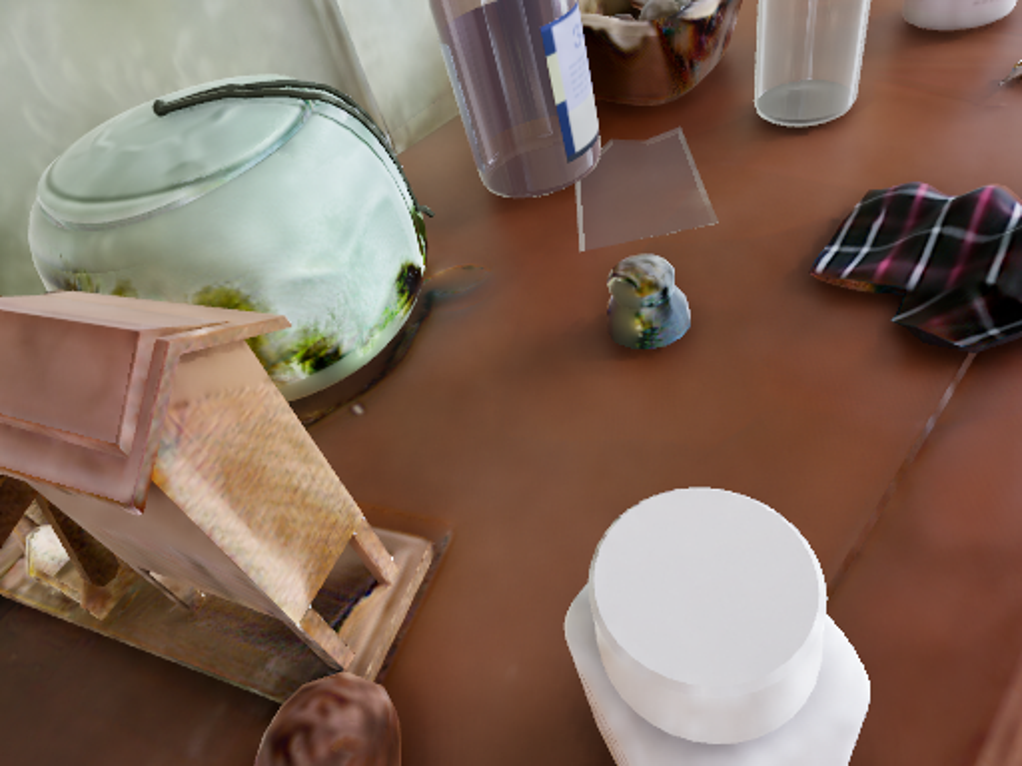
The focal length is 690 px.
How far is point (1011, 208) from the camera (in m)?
0.235
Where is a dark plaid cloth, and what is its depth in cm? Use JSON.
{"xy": [977, 270], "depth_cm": 21.9}
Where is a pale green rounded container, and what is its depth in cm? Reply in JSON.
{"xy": [78, 194], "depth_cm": 21.4}
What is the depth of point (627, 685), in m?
0.105
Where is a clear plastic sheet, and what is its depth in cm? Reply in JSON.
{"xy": [657, 188], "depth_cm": 30.9}
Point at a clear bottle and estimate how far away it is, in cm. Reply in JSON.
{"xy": [543, 122], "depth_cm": 30.3}
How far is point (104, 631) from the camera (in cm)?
20.1
